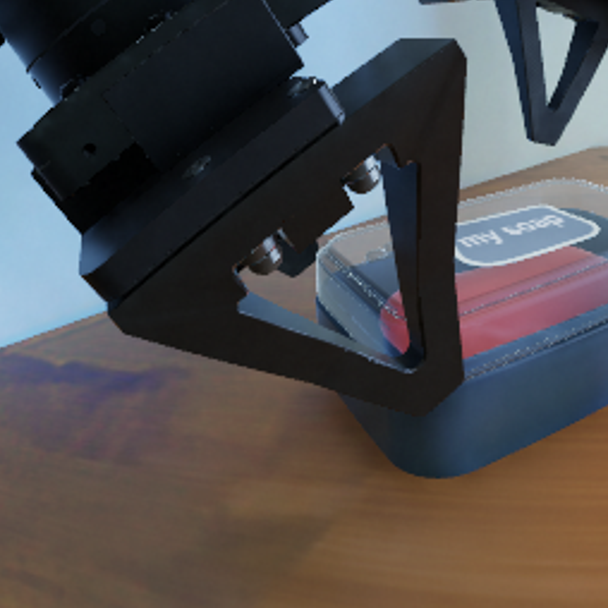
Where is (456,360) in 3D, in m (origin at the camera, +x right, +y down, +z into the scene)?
(0.034, 0.013, 0.134)

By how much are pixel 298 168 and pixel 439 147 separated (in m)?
0.03

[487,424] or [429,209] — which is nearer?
[429,209]

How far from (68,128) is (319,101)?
4.1cm

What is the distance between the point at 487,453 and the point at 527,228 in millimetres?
73

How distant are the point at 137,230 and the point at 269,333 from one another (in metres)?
0.03

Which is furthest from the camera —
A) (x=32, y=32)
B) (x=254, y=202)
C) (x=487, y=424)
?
(x=487, y=424)

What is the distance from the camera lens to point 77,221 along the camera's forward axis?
104 millimetres

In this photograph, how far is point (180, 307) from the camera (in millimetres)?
92

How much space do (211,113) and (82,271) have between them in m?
0.03

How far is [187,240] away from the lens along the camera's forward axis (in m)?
0.09

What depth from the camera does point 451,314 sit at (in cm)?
12.6

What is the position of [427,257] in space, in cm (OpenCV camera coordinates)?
(2.3, -0.9, 11.4)

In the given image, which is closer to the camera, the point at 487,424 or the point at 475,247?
the point at 487,424

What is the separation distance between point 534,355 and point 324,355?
7.0 cm

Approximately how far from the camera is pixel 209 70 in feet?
0.31

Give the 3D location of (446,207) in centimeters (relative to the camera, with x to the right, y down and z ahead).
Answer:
(2.6, -1.8, 10.8)

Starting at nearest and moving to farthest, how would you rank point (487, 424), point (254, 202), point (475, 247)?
point (254, 202) < point (487, 424) < point (475, 247)

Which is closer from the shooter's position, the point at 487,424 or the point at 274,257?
the point at 274,257

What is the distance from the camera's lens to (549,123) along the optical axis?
230 millimetres

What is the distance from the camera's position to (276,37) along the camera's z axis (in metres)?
0.10

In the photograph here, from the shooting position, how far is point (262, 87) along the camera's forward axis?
9.9 cm

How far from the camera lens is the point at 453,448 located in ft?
0.52
